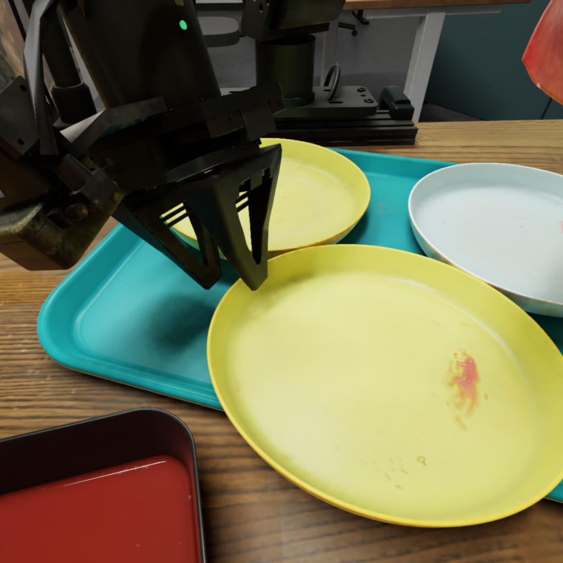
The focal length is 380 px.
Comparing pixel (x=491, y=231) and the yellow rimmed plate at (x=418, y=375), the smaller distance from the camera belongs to the yellow rimmed plate at (x=418, y=375).
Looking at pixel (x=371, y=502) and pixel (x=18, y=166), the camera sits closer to pixel (x=18, y=166).
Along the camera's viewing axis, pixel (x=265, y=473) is 7.3 inches out.
